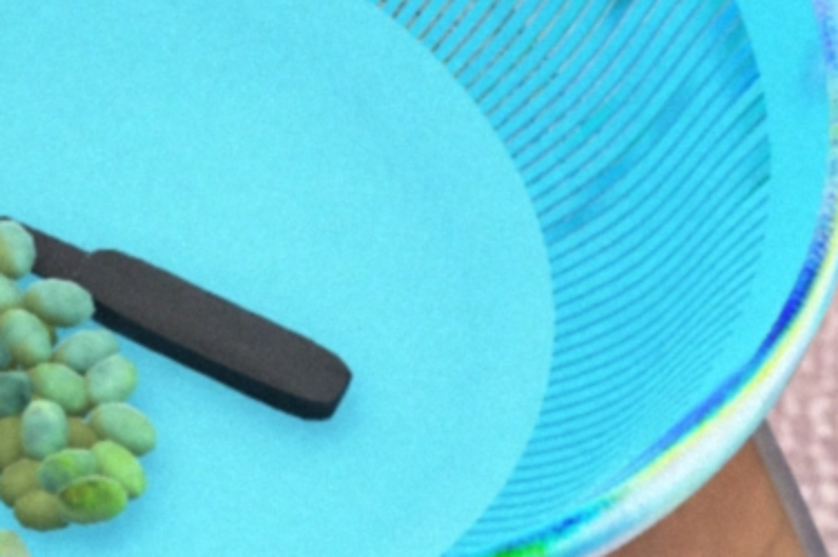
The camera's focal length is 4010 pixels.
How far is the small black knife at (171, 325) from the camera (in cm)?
86.3
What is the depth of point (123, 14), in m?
0.869
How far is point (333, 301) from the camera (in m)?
0.836
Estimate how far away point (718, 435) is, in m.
0.720
